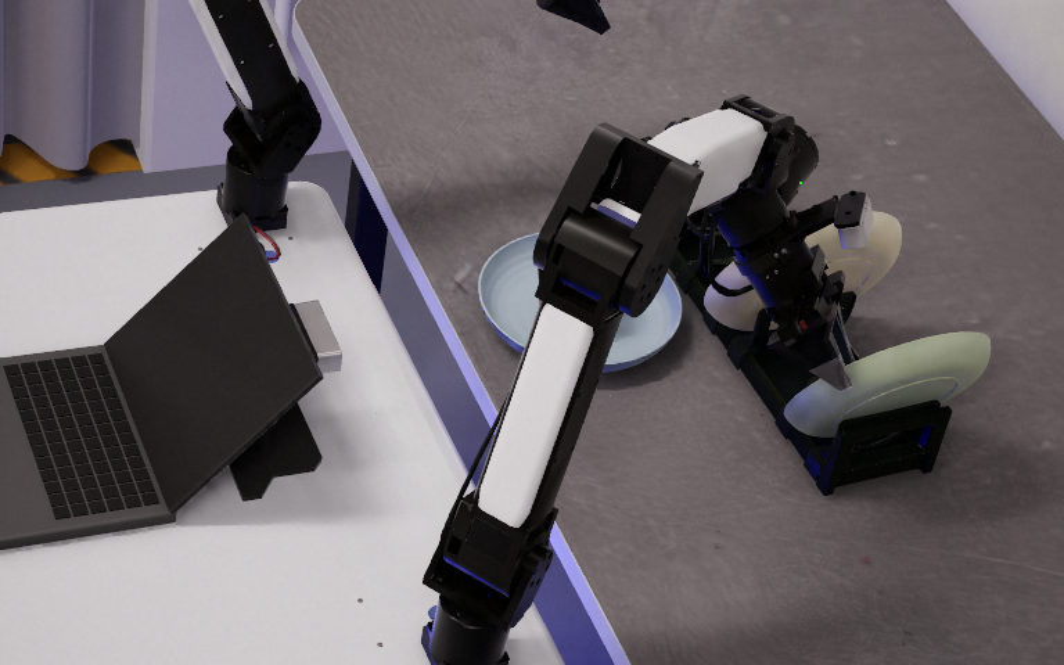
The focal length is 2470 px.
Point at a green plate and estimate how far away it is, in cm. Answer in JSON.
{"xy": [966, 359], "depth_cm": 213.9}
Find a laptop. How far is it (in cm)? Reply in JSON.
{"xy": [129, 459], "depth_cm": 210.1}
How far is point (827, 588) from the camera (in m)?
2.126
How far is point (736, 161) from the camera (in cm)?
193.3
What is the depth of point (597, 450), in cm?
222.0
